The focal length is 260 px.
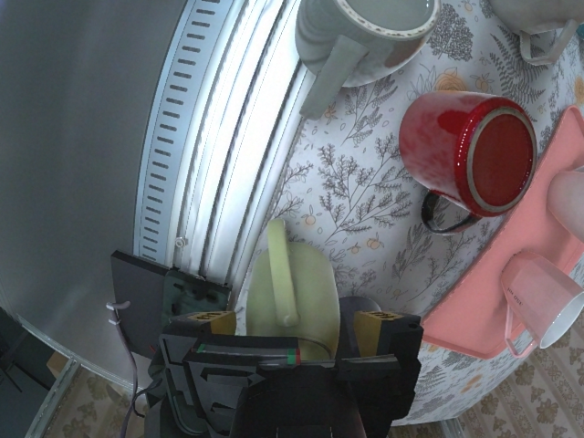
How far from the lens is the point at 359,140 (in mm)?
202

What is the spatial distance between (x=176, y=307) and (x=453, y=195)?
285mm

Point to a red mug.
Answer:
(500, 142)

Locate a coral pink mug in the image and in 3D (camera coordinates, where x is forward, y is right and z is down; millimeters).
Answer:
(553, 307), at (158, 269, 92)

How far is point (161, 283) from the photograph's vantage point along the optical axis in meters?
0.245

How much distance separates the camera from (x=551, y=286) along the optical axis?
17.1 cm

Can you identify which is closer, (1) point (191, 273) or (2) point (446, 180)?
(2) point (446, 180)

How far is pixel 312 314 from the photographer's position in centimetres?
16.6

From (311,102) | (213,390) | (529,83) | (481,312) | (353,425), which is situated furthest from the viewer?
(481,312)

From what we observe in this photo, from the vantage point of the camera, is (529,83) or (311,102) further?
(529,83)

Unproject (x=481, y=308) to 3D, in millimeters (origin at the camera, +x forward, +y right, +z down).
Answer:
(287, 271, 129)

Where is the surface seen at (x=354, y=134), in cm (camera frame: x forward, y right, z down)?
(20.1, 5.1, -6.9)

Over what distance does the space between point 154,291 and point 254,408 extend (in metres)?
0.220

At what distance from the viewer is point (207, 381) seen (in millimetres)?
95

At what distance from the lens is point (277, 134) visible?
212mm

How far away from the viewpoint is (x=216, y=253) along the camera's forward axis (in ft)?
0.815

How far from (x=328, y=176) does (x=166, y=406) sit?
25.1cm

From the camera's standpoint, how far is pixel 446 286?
0.269m

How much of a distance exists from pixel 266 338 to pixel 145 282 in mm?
199
